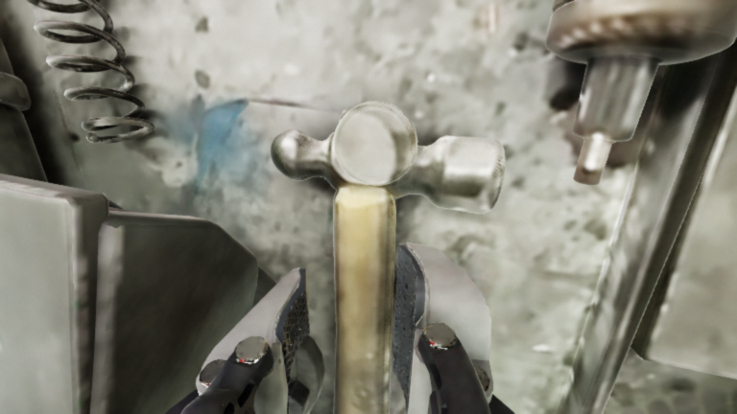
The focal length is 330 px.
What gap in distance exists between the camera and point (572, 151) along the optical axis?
0.426ft

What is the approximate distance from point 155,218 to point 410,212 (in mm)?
96

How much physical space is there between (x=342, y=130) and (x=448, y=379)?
3.34 inches

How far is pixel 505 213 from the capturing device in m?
0.139

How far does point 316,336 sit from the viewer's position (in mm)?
168

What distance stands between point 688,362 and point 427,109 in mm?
139

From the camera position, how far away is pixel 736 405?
14.2 cm

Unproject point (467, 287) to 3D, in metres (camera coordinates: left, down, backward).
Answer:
(-0.027, 0.022, -0.089)

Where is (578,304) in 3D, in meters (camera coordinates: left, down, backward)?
(-0.090, 0.042, -0.141)

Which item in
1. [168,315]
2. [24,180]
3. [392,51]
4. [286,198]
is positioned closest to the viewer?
[24,180]

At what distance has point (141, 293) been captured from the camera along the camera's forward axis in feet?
0.272

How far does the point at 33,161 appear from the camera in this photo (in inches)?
6.36

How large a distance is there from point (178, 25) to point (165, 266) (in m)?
0.120

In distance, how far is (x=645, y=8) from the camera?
80mm

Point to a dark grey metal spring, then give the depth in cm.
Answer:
[104, 92], 13.5 cm

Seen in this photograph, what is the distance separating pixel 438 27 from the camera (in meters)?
0.130

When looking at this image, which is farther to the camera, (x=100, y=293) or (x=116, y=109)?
(x=116, y=109)

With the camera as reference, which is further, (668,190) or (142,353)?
(668,190)

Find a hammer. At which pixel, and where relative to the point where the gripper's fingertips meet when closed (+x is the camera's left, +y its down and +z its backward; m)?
[381,133], offset (-0.011, -0.054, 0.021)
